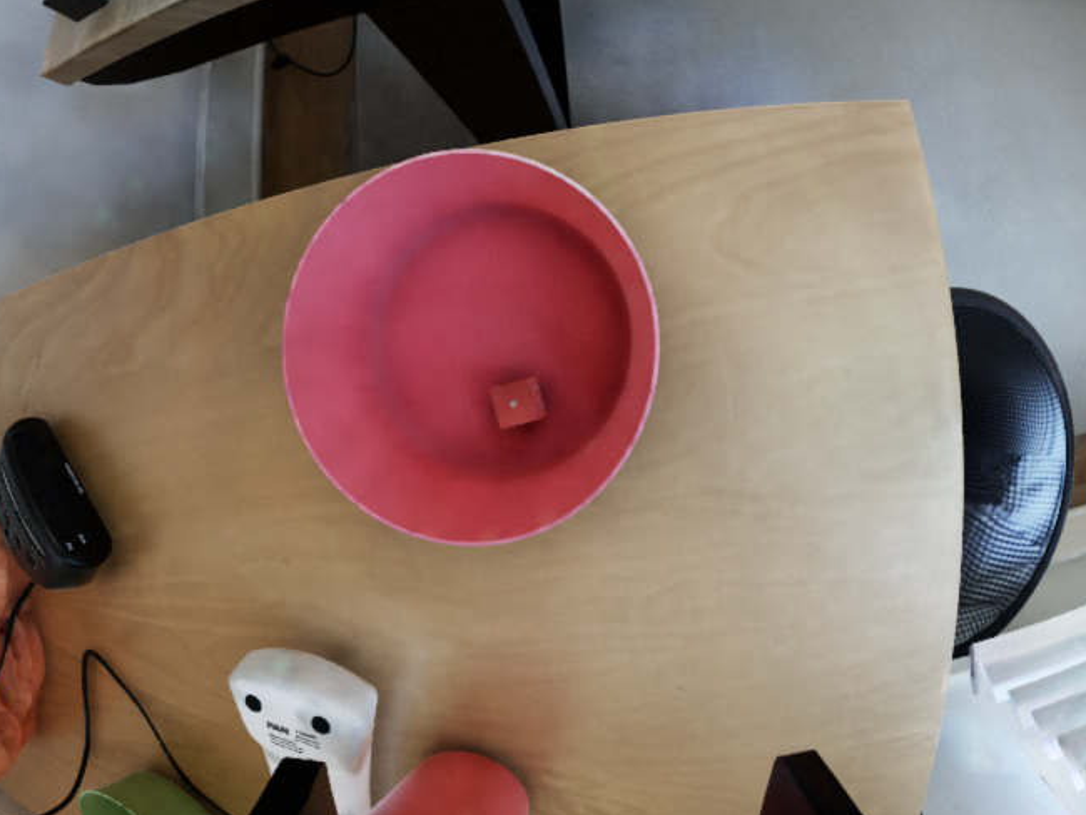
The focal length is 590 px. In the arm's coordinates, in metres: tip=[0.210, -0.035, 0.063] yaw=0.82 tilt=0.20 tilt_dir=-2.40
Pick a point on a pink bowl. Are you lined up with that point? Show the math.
Pink bowl: pixel (413, 258)
Going straight down, the gripper lands at: (607, 553)
Error right in the image ≈ -0.073 m
Error up in the image ≈ 0.111 m
Image right, in the arm's axes = (cos(yaw), sin(yaw)) = (cos(0.82), sin(0.82)) = (0.682, 0.731)
Image up, in the arm's axes = (-sin(yaw), cos(yaw)) = (-0.731, 0.682)
Move = error right × image right + error up × image up = -0.073 × (0.682, 0.731) + 0.111 × (-0.731, 0.682) = (-0.131, 0.022) m
Goal = tip + move = (0.210, -0.035) + (-0.131, 0.022) = (0.079, -0.013) m
Distance to move = √((-0.131)² + 0.022²) = 0.133 m
Lined up (within 0.02 m)? 0.133 ≥ 0.02, so no
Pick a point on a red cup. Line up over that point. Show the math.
Red cup: pixel (441, 802)
Going straight down, the gripper lands at: (607, 553)
Error right in the image ≈ -0.051 m
Error up in the image ≈ -0.090 m
Image right, in the arm's axes = (cos(yaw), sin(yaw)) = (cos(0.82), sin(0.82)) = (0.682, 0.731)
Image up, in the arm's axes = (-sin(yaw), cos(yaw)) = (-0.731, 0.682)
Move = error right × image right + error up × image up = -0.051 × (0.682, 0.731) + (-0.090) × (-0.731, 0.682) = (0.031, -0.099) m
Goal = tip + move = (0.210, -0.035) + (0.031, -0.099) = (0.241, -0.134) m
Distance to move = √(0.031² + (-0.099)²) = 0.104 m
Lined up to begin with (within 0.02 m)? 0.104 ≥ 0.02, so no
